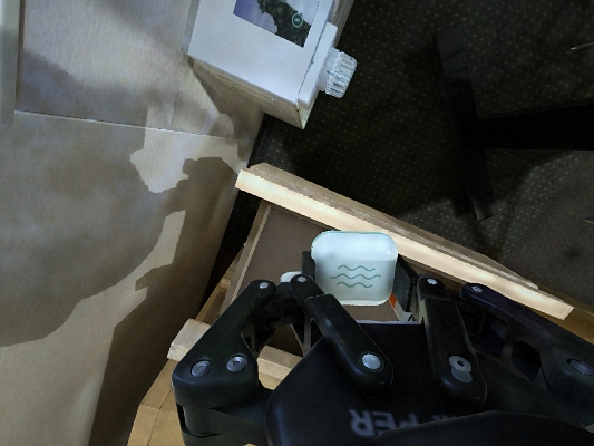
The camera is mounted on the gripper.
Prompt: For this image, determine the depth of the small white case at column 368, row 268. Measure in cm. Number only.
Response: 14.3

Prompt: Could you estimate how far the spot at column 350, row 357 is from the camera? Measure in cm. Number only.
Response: 6.9

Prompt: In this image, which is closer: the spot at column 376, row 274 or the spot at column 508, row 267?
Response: spot at column 376, row 274

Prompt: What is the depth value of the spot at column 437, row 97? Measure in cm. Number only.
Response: 78.8

